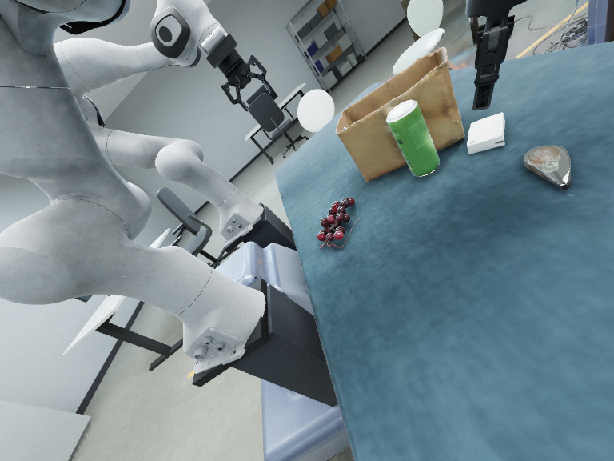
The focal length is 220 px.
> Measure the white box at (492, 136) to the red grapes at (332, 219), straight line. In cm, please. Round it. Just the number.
33
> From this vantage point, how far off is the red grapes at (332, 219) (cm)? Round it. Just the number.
51
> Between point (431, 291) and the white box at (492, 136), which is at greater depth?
white box at (492, 136)
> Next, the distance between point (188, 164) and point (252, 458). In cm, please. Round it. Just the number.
139
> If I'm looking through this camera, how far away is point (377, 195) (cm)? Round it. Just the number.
52
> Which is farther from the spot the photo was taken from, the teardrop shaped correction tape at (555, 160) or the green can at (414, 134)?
green can
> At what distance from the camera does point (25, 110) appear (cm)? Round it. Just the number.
23
